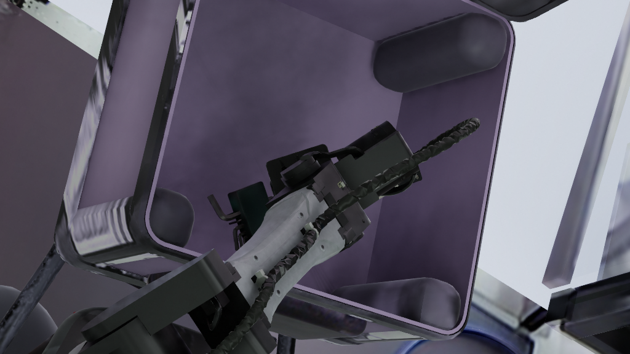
Subtracting the depth of pixel 491,7 from that of pixel 423,352 gives 127 centimeters.
The additional distance from the camera to pixel 43,49, beyond pixel 105,171, is 112 centimeters.
Along the camera's viewing axis, pixel 498,110 is 168 centimeters out.
Pixel 341,281 sits 177 centimeters from the camera.
From where the picture was taken, pixel 207,91 is about 171 centimeters away.
The distance of pixel 207,91 from pixel 341,281 is about 27 centimeters.
